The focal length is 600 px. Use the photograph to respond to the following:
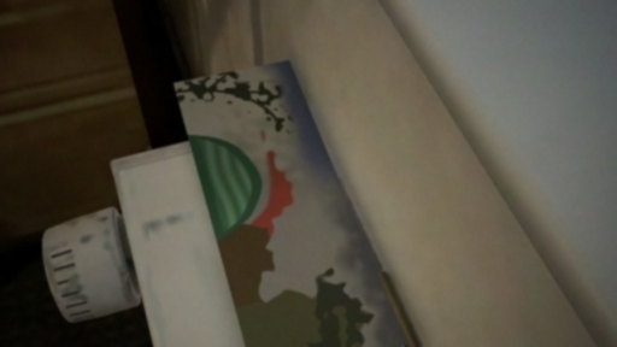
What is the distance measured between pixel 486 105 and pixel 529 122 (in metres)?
0.012

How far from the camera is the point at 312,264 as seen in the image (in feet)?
1.035

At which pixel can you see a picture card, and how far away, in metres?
(239, 134), 0.358 metres

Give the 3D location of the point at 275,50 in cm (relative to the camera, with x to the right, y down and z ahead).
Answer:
(-2.4, -8.8, 42.5)

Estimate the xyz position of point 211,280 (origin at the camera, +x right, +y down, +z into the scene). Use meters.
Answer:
(-0.050, 0.055, 0.309)

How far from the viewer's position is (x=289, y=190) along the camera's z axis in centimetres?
33.9

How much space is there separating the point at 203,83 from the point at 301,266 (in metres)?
0.139

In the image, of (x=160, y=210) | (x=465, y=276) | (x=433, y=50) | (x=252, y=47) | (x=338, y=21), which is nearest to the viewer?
(x=433, y=50)

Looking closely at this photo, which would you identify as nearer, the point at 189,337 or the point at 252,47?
the point at 189,337

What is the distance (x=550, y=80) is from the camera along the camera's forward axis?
0.170 metres

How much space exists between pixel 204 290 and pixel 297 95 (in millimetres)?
139

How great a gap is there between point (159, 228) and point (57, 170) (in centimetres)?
59.7

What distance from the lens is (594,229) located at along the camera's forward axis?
0.144 meters

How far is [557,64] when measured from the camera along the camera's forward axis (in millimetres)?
173

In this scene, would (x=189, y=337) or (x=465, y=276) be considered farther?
(x=189, y=337)

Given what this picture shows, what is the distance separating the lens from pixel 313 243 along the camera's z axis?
322 millimetres

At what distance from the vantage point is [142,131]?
0.850 metres

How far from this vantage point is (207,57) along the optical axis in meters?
0.793
